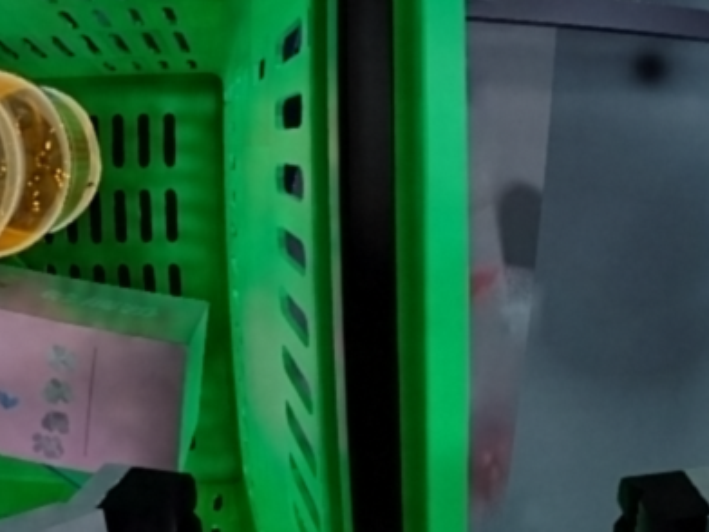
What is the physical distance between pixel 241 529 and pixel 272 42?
221 millimetres

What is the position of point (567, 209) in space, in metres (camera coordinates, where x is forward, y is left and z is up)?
(1.041, -0.329, 0.085)

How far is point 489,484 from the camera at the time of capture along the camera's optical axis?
1.117 m

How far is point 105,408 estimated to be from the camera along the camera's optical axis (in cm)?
20.7

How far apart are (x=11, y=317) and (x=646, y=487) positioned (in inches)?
7.24

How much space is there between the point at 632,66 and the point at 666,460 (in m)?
0.711

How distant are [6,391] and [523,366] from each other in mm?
964

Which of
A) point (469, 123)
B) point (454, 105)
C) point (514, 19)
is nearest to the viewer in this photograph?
point (454, 105)

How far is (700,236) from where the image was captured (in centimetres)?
107.9

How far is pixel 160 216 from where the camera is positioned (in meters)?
0.298

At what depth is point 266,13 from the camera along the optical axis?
0.148 metres

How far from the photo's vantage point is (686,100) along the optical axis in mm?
1030

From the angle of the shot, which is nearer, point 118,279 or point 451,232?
point 451,232

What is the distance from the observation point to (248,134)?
0.620 ft

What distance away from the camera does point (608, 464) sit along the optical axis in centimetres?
114.0

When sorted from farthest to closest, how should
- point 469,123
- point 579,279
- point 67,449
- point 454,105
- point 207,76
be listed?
1. point 579,279
2. point 469,123
3. point 207,76
4. point 67,449
5. point 454,105

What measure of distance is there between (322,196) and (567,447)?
3.694ft

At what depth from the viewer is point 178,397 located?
209 millimetres

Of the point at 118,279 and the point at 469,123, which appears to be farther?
the point at 469,123

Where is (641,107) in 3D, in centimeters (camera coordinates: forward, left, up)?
(102.4, -45.8, 24.8)

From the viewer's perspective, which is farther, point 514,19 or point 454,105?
point 514,19

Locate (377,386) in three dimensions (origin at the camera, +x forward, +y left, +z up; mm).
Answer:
(96, -3, -17)

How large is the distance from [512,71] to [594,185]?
0.732 ft
